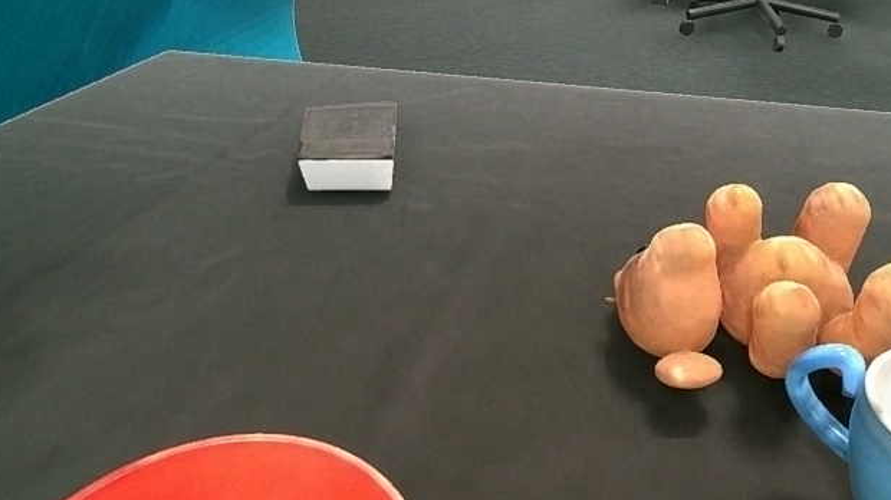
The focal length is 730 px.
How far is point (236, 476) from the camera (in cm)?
15.6
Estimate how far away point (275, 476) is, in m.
0.16
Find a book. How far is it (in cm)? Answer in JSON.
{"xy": [354, 142], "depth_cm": 43.5}
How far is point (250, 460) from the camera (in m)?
0.15
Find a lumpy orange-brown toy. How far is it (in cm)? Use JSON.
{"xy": [750, 293], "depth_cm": 29.4}
